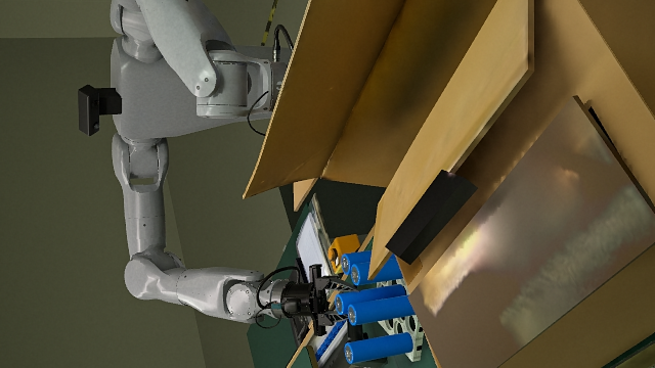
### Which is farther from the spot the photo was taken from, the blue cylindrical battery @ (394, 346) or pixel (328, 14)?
blue cylindrical battery @ (394, 346)

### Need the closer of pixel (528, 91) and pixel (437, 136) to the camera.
pixel (528, 91)

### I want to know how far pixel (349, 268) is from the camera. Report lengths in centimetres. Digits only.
136.6

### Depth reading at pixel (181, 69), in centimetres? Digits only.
108.0

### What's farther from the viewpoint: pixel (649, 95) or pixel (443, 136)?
pixel (443, 136)

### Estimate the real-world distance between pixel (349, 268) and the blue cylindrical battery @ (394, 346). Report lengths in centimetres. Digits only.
19.0

